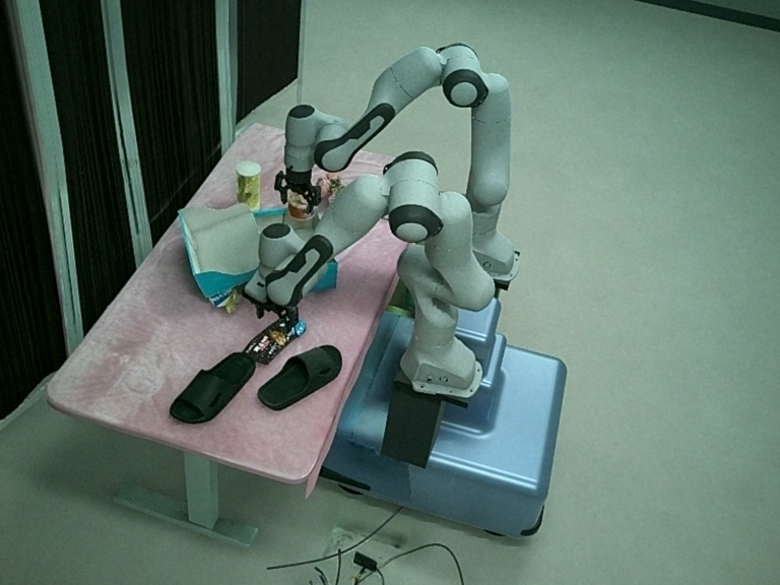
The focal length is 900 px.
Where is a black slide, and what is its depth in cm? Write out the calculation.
Position in the image: (291, 376)
Edges: (289, 358), (310, 394)
Apparent size = √((310 − 289)² + (394 − 358)²) = 42 px
Physical size ≈ 11.2 cm
Distance from the camera = focal length × physical size / apparent size = 900 × 11.2 / 42 = 240.0 cm
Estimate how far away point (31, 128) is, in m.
2.362
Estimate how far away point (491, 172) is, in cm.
250.0
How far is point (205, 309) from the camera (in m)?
2.563
